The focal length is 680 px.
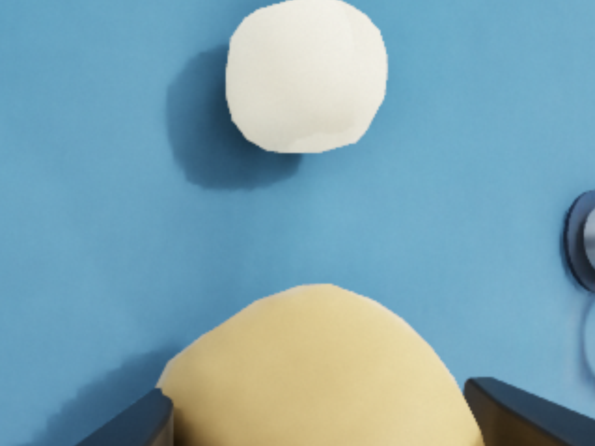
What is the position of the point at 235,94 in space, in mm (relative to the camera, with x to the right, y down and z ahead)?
(-12, -24, 132)

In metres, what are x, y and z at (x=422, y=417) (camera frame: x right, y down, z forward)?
(0.016, 0.024, 0.085)

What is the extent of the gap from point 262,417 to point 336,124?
0.061 metres

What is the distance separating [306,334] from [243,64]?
56 millimetres

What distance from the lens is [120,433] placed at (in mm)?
84

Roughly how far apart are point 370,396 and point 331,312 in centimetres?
1.8

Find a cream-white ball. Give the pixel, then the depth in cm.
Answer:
(280, 56), 12.3 cm

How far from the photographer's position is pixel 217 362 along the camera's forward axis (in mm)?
98

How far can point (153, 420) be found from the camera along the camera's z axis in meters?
0.089

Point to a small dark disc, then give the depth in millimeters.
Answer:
[575,243], 197 millimeters

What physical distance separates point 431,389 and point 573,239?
0.124m

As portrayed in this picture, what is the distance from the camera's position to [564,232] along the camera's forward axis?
7.74 inches

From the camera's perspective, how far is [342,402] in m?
0.085

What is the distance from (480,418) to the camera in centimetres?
10.2

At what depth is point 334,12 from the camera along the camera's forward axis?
0.410ft

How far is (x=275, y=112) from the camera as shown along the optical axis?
127 millimetres
